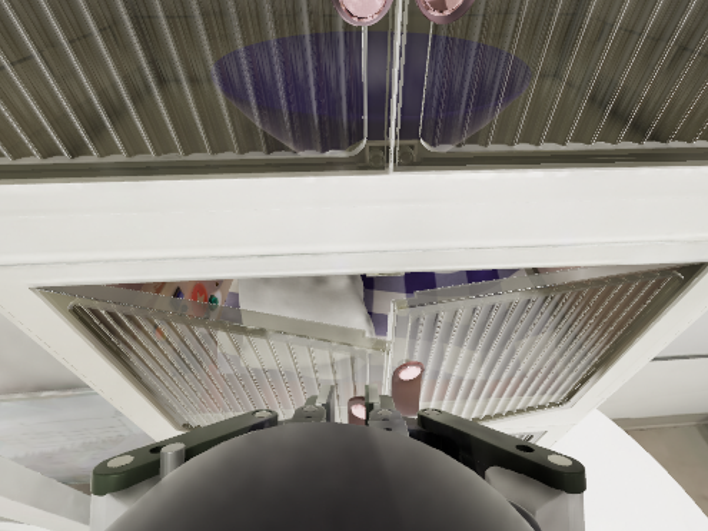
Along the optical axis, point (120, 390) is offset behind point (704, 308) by 0.050m.
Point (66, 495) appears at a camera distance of 0.611m.
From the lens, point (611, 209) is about 0.162m away.
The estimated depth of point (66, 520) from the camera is 0.626m.
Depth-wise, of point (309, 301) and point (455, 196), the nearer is point (455, 196).
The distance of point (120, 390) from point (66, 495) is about 0.565m.
